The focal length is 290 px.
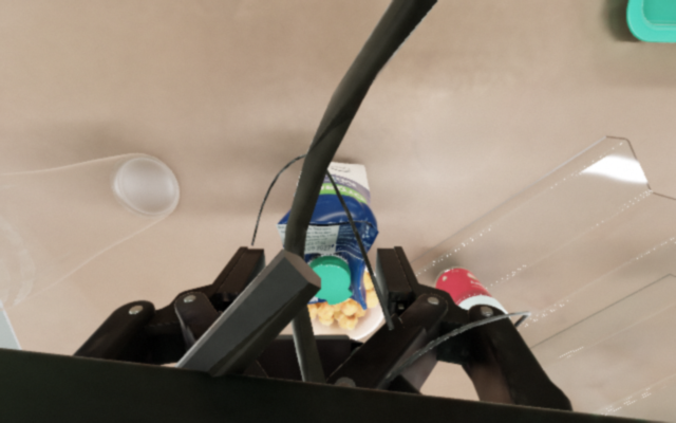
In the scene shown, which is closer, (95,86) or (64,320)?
(95,86)

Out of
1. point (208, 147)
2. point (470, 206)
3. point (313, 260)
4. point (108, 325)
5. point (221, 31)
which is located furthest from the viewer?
point (470, 206)

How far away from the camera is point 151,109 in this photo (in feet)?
1.109

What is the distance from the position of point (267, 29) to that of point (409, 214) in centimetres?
27.2

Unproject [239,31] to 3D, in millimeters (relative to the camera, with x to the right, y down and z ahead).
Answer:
(-108, -196, 313)

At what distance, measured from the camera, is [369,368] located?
0.082 m

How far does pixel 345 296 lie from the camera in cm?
20.2

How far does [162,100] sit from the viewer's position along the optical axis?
0.335 metres

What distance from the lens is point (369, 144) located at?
13.79 inches

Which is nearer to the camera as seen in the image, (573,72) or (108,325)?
(108,325)

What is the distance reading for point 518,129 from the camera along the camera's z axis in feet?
1.131

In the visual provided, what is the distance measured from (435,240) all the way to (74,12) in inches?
19.37

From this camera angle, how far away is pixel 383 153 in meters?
0.354

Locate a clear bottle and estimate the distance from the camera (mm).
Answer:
[32,255], 186 mm

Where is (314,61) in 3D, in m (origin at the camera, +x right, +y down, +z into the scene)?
(-0.027, -0.168, 0.322)

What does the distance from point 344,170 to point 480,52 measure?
8.20 inches

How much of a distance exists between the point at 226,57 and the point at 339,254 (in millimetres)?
265

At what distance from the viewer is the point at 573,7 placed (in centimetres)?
30.6
